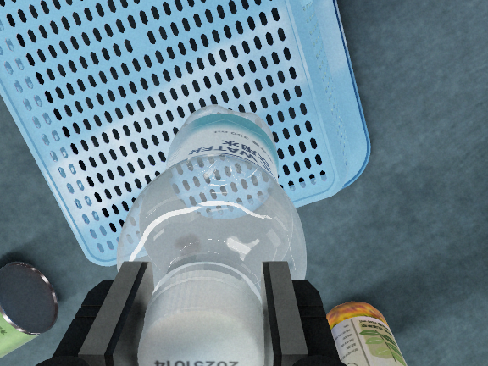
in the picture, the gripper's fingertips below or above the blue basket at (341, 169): below
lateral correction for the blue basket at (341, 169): right
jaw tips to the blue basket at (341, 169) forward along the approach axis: 185 millimeters
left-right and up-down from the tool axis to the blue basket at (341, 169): right by 78 millimeters; down by 27 millimeters
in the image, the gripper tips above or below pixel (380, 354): above
